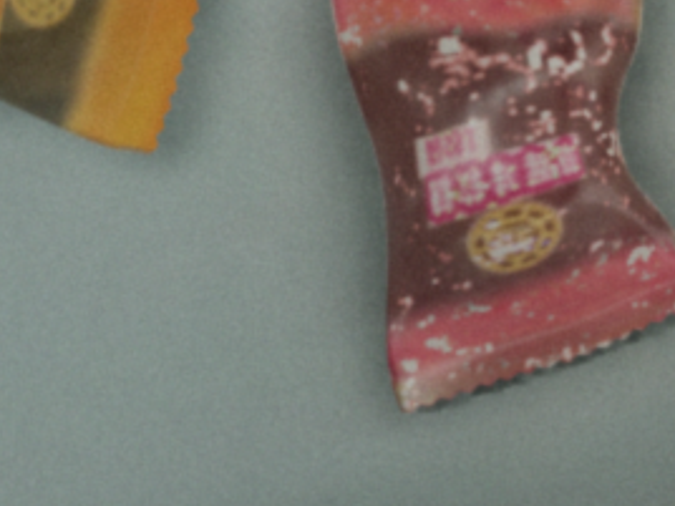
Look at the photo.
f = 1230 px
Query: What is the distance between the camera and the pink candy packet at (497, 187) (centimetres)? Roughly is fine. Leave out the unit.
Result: 18
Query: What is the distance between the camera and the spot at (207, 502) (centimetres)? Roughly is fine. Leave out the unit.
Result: 22
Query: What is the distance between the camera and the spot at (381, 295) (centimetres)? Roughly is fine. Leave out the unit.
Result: 21
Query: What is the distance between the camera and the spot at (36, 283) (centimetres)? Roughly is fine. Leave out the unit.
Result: 22
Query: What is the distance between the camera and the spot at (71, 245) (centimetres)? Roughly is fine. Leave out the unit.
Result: 22
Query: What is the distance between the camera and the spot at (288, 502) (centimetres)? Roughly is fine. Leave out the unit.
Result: 22
